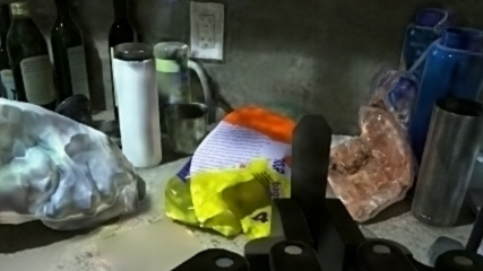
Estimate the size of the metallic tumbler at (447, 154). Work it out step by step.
Real span ≈ 19.7 cm
Endpoints: (425, 223), (466, 99)
Span in pixels = √((466 − 425)² + (223 − 99)²) = 131 px
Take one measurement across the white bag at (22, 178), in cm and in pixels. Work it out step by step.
Real span ≈ 17.3 cm
Endpoints: (17, 223), (32, 103)
Span in pixels = √((32 − 17)² + (223 − 103)²) = 121 px
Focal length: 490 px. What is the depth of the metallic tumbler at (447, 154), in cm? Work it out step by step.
Distance = focal length × real span / span in pixels = 490 × 19.7 / 131 = 73.7 cm
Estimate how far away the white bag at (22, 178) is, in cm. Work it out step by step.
Distance = focal length × real span / span in pixels = 490 × 17.3 / 121 = 70.1 cm
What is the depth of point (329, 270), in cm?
15.2
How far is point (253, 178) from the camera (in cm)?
72.4
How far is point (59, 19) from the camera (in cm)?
102.8
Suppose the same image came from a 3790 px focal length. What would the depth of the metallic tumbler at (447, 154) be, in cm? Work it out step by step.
Distance = focal length × real span / span in pixels = 3790 × 19.7 / 131 = 569.9 cm
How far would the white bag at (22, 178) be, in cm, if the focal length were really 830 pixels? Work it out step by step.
Distance = focal length × real span / span in pixels = 830 × 17.3 / 121 = 118.7 cm
